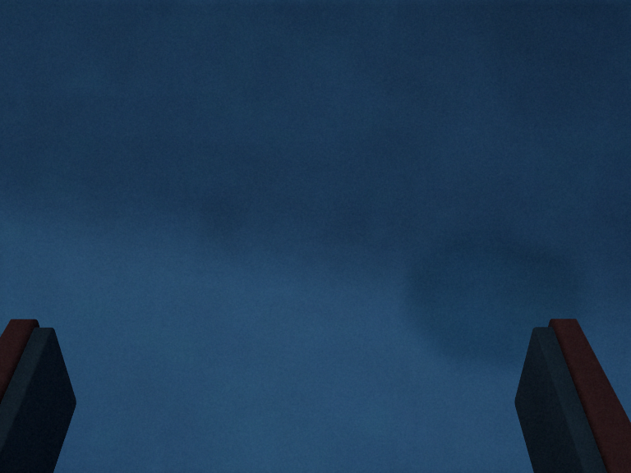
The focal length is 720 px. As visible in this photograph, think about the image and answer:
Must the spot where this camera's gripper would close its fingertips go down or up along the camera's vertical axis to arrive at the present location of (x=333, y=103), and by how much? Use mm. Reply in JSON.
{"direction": "up", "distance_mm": 127}

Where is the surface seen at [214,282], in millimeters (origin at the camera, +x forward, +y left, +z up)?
(593, 84, -38)

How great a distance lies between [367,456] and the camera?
0.57 metres

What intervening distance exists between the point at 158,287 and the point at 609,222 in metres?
0.37

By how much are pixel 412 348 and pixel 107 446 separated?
0.26 m

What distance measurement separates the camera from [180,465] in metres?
0.58

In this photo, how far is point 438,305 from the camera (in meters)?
0.58

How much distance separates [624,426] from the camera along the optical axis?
0.329 ft

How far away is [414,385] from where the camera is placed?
1.881ft

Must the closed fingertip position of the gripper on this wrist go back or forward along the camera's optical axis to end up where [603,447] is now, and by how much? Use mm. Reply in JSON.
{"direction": "back", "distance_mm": 37}

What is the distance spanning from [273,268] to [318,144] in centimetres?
11.0

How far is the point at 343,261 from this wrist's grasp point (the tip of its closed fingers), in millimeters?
455

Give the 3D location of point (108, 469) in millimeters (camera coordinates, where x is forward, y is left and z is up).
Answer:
(579, 167, -188)

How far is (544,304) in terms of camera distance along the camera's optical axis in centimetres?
57.5

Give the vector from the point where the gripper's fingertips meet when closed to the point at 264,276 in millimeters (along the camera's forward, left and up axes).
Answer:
(456, 38, -19)

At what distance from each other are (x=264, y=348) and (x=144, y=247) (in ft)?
0.43

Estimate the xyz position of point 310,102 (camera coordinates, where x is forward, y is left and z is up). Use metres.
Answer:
(0.606, 0.005, 0.114)

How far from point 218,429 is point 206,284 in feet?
0.39

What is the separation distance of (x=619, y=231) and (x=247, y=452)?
34.8 cm

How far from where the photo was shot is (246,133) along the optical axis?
1.989 ft

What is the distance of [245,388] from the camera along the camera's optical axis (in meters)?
0.58

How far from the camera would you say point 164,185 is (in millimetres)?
605
